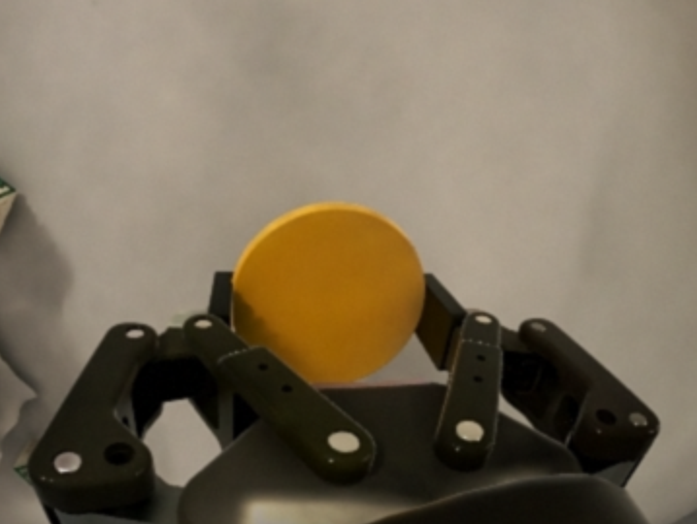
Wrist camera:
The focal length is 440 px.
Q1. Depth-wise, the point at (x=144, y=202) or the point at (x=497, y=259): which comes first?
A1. the point at (x=144, y=202)

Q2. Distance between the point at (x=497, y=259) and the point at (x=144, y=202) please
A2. 18.8 centimetres

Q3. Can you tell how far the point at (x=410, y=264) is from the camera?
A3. 15.5 centimetres

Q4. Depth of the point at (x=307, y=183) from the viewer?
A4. 20.1 centimetres

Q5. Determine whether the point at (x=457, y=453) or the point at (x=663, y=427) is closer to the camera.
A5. the point at (x=457, y=453)

